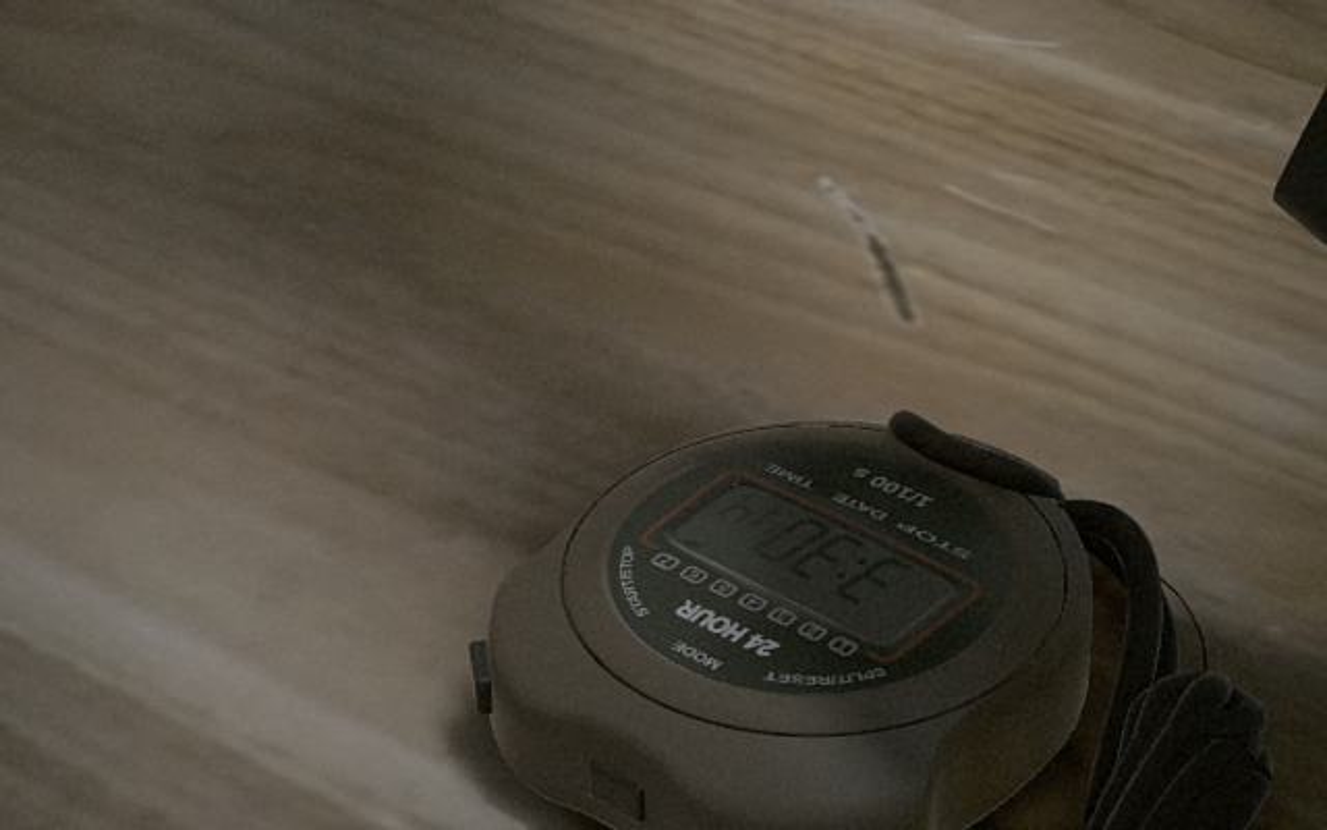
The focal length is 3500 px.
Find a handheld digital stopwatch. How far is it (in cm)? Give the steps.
Position in the image: (774, 706)
Opposite edges: (487, 624), (1092, 624)
Size in the image = 1092 − 487 = 605 px
Real size ≈ 6.6 cm
Depth = focal length × real size ÷ size in the image = 3500 × 6.6 ÷ 605 = 38.2 cm
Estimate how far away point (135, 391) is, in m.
0.45
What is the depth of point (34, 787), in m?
0.39
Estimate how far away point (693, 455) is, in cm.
40.2
